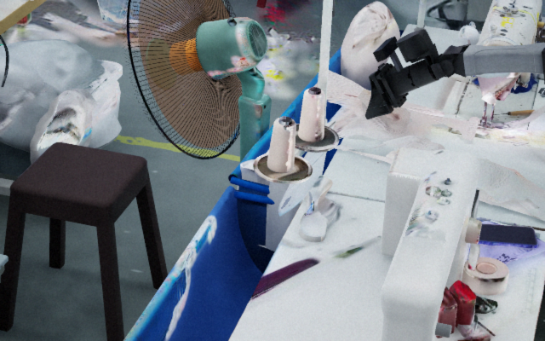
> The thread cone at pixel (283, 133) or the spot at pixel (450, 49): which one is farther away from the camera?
the spot at pixel (450, 49)
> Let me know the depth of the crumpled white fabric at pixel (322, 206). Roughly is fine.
2.5 m
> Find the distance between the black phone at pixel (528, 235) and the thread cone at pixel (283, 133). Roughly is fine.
0.6 m
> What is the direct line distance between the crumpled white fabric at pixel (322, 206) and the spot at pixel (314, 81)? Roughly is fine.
0.7 m
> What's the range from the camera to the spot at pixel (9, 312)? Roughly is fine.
3.4 m
